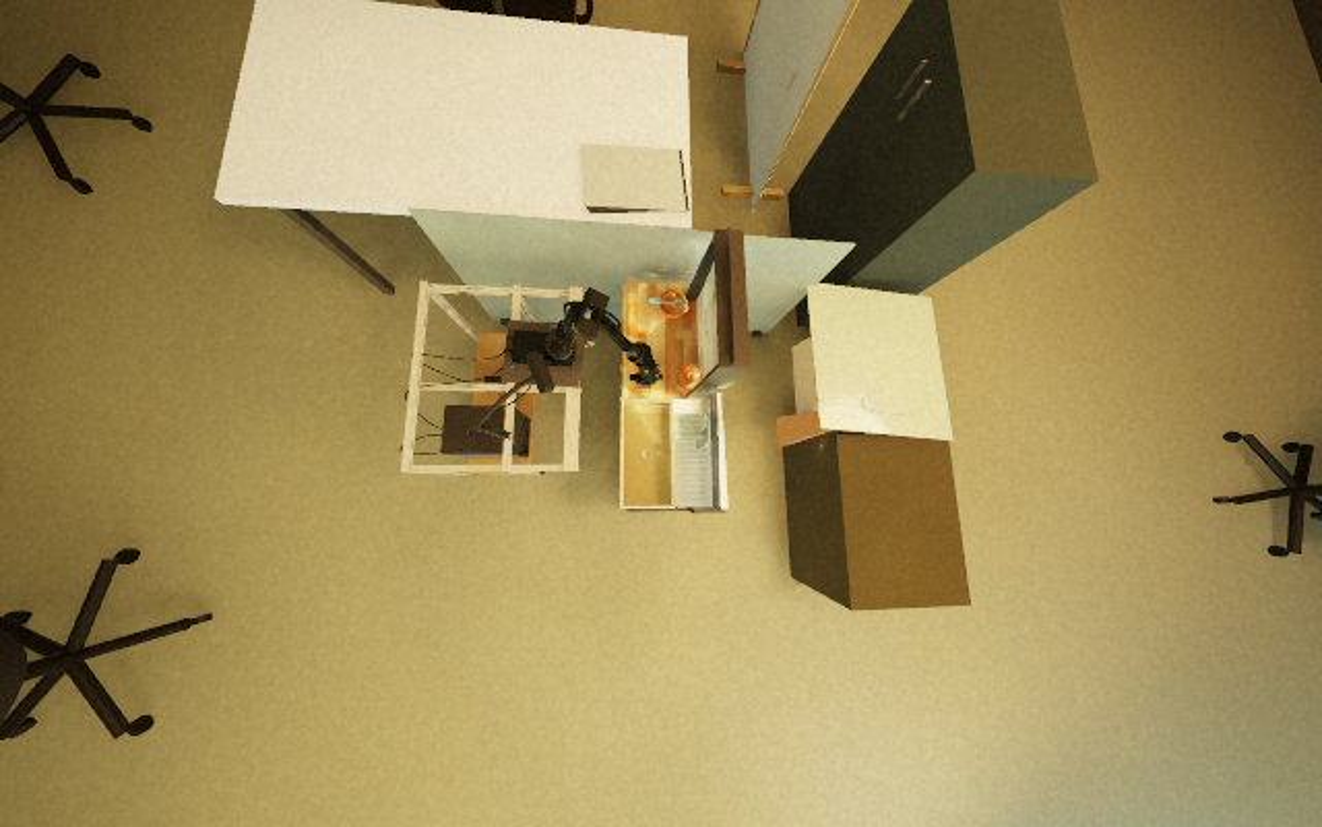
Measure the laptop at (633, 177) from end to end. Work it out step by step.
Physical span ≈ 30.8 cm
Edge pixels: (582, 177), (685, 177)
Span in the image = 685 - 582 = 103 px
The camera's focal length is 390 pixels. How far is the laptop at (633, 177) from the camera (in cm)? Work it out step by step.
Distance from the camera = focal length × physical span / span in the image = 390 × 30.8 / 103 = 116.6 cm
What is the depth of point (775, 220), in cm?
202.3
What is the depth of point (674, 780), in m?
1.54
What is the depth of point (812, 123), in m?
2.15
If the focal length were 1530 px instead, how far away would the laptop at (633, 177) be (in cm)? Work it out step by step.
Distance from the camera = focal length × physical span / span in the image = 1530 × 30.8 / 103 = 457.5 cm
